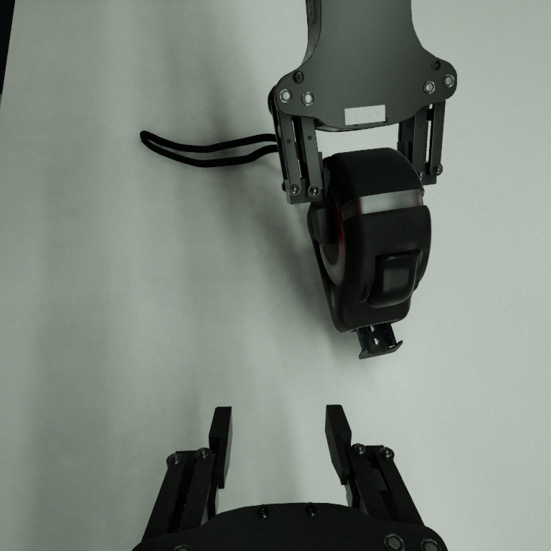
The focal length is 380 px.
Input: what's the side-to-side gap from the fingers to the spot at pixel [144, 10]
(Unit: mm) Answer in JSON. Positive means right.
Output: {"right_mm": -119}
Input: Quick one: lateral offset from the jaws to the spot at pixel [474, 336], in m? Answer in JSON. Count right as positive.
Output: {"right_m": 0.138}
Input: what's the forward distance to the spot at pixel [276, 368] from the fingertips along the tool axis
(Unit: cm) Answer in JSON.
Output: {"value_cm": 6.6}
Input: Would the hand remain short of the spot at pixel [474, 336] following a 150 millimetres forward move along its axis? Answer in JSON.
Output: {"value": false}
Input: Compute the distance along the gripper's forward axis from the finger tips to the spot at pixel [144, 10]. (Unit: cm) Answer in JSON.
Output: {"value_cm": 29.6}
